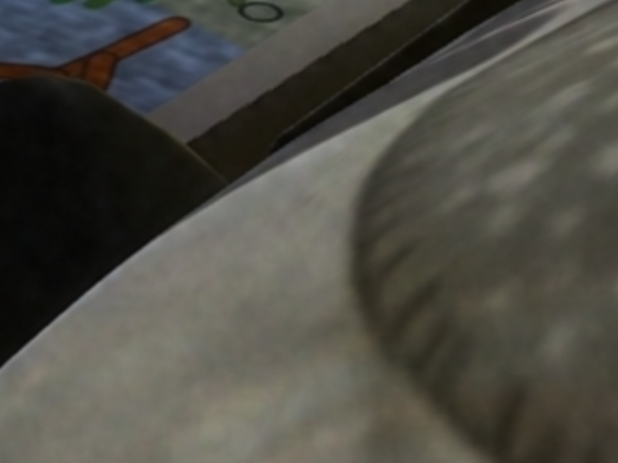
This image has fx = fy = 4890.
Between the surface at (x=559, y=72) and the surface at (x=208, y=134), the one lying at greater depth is the surface at (x=208, y=134).
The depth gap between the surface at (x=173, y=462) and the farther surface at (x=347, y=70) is 421 mm.
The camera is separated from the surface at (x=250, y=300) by 462 mm.
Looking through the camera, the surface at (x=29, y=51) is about 876 mm away.
